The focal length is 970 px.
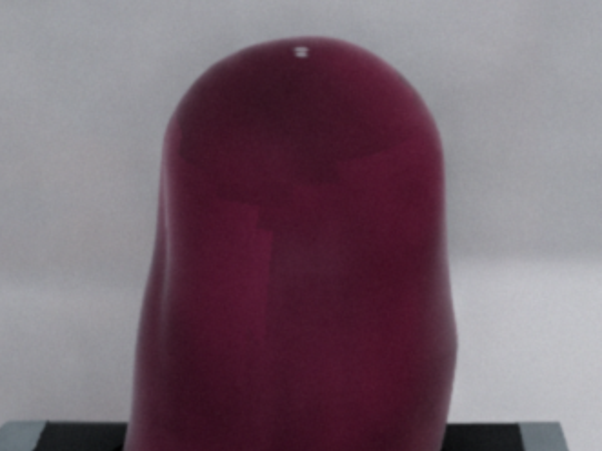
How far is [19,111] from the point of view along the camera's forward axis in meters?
0.145

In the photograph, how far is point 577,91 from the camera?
0.458ft

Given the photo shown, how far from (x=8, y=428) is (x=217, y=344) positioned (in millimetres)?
41

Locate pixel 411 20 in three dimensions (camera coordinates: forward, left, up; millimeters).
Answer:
(136, -16, 29)

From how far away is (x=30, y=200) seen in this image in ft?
0.499

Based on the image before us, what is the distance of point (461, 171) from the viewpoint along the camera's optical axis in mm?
146

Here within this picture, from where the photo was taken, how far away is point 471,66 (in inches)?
5.45

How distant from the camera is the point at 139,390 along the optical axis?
93 millimetres

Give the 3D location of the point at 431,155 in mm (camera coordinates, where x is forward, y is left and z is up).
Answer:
(83, -11, 6)

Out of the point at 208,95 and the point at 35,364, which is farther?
the point at 35,364

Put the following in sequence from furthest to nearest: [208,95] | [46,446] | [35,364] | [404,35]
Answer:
[35,364] → [404,35] → [46,446] → [208,95]

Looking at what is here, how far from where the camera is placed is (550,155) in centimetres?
14.4

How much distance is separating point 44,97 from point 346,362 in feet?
0.264

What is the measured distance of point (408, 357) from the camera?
0.085 metres

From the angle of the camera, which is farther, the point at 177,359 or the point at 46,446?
the point at 46,446

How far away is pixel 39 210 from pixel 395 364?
85 millimetres

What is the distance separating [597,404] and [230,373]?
10.3cm

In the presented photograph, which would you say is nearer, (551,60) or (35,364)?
(551,60)

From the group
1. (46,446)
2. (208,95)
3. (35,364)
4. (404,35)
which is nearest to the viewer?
(208,95)

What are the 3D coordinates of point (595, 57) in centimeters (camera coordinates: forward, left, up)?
(13.7, -4.2, 2.4)

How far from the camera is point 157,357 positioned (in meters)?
0.089

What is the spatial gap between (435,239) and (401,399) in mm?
14
